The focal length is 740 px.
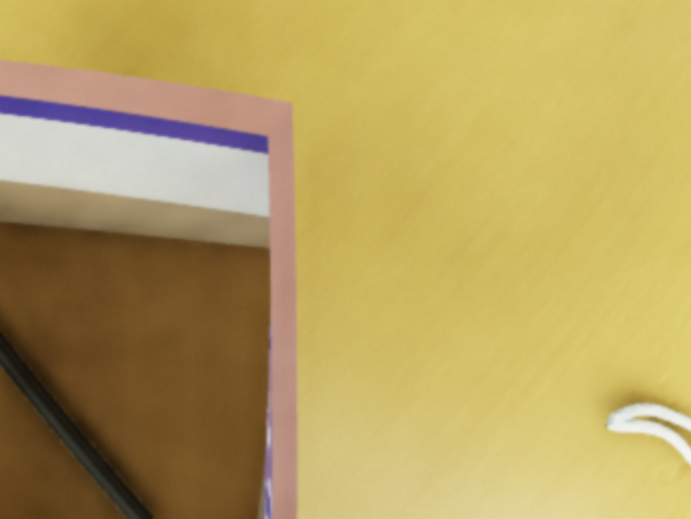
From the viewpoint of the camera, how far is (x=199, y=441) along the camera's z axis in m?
0.316

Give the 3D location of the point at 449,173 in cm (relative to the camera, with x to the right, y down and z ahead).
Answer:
(4.9, -4.0, 34.7)

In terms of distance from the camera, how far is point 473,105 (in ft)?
1.154

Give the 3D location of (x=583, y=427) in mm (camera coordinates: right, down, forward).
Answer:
(120, 81, 351)

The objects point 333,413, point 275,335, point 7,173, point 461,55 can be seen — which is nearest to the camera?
point 275,335

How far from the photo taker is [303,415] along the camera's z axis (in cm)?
32.8

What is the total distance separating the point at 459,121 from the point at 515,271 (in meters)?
0.076

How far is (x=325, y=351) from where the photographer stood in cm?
33.2

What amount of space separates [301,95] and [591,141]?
14.8 cm

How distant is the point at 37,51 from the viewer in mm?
318

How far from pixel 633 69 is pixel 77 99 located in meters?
0.341

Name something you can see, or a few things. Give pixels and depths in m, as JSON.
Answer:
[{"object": "black pen", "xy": [107, 473], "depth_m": 0.299}]

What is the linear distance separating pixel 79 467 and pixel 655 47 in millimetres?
362

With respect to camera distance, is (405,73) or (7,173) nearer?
(7,173)

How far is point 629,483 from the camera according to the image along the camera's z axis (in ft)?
1.163

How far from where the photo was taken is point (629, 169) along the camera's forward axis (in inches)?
14.35

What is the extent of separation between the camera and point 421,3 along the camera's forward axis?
0.351 meters
